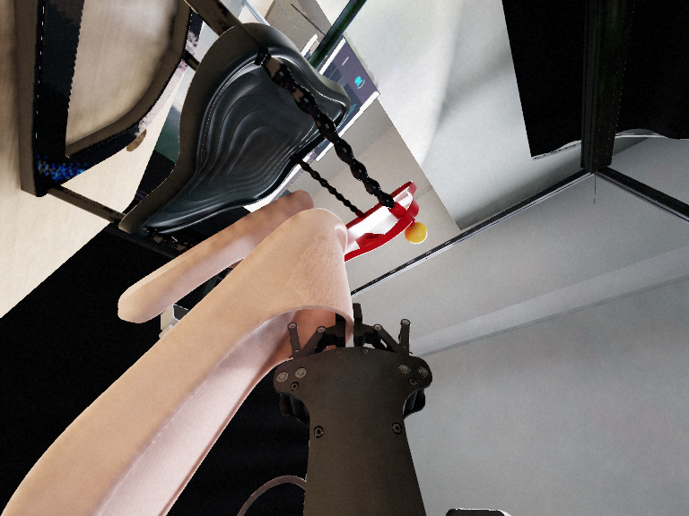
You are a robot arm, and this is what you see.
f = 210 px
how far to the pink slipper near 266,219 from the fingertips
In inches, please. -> 6
